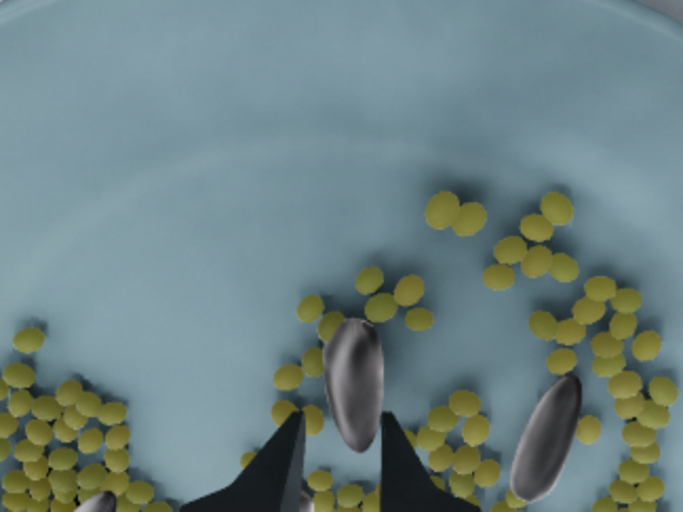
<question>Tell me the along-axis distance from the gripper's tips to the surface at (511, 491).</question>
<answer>0.3 inches.</answer>
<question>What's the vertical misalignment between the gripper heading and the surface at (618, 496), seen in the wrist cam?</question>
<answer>0.7 inches down.</answer>
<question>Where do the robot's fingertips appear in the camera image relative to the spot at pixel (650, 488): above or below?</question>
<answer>Above.</answer>
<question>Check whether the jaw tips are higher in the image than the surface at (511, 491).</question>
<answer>Yes.</answer>
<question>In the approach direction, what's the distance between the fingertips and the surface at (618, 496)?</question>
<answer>0.2 inches.</answer>
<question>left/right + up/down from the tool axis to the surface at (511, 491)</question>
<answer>1.2 inches to the right, 0.7 inches down.</answer>
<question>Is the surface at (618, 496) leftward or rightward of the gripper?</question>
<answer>Right.</answer>
